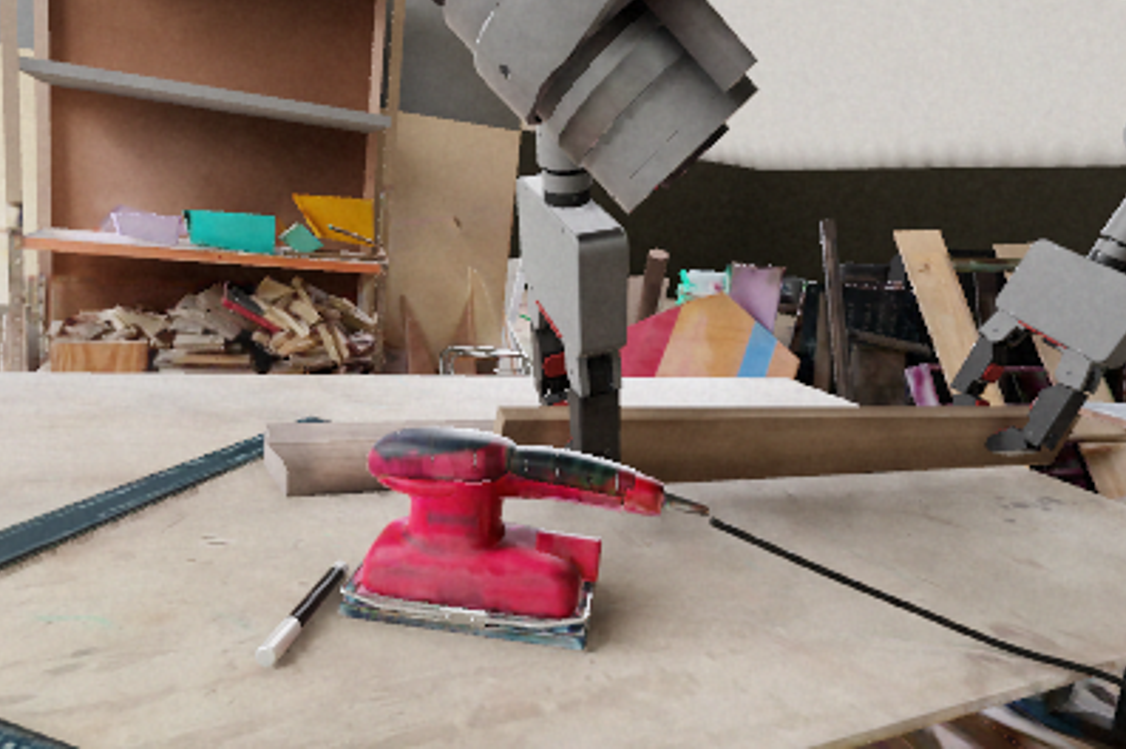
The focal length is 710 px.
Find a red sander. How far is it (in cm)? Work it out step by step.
Position in the image: (432, 574)
Edges: (511, 640), (540, 445)
Apparent size = √((540 − 511)² + (640 − 445)²) = 197 px
Physical size ≈ 14.6 cm
Depth = focal length × physical size ÷ apparent size = 710 × 14.6 ÷ 197 = 52.6 cm
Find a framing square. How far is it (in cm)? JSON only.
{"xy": [72, 520], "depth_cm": 63.4}
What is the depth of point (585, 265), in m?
0.571
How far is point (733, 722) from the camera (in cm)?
47.8
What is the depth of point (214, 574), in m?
0.582
